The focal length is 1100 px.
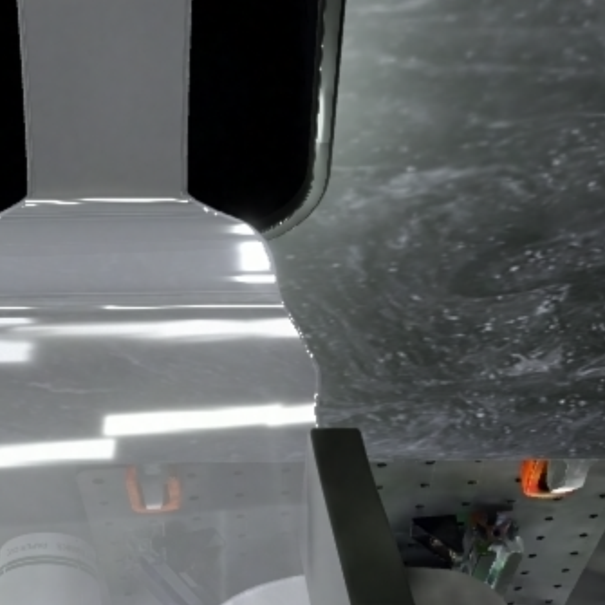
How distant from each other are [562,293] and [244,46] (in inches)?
8.16

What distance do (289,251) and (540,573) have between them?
1.503ft

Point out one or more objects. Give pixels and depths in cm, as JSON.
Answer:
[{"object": "grey utensil", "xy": [78, 398], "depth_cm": 14.9}]

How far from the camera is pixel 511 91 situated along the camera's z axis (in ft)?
0.987

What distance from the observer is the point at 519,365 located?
403 mm

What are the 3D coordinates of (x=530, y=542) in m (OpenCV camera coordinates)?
(0.137, 0.147, 0.690)

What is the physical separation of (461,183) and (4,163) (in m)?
0.180

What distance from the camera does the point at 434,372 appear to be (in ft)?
1.318

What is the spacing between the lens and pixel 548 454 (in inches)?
17.91

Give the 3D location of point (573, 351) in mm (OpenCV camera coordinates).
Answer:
(93, 17, 399)

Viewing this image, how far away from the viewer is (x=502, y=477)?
0.621m

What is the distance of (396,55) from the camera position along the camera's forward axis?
11.29 inches

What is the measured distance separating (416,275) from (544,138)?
6.3 centimetres

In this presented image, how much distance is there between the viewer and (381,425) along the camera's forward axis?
427mm

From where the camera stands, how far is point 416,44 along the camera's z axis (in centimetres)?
28.5
